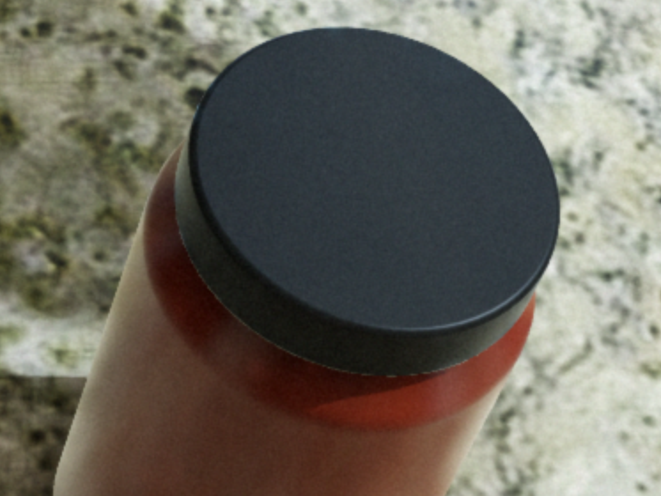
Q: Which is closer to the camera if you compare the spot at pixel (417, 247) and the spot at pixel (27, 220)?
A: the spot at pixel (417, 247)
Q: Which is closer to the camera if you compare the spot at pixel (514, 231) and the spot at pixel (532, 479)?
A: the spot at pixel (514, 231)
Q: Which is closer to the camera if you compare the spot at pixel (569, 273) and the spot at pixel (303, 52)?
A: the spot at pixel (303, 52)
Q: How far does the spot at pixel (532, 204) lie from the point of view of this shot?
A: 0.522m
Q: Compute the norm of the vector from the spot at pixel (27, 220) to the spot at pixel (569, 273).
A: 0.122m
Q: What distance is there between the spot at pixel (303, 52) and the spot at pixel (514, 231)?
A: 0.049m
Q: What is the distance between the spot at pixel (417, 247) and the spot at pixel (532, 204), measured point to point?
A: 0.024m
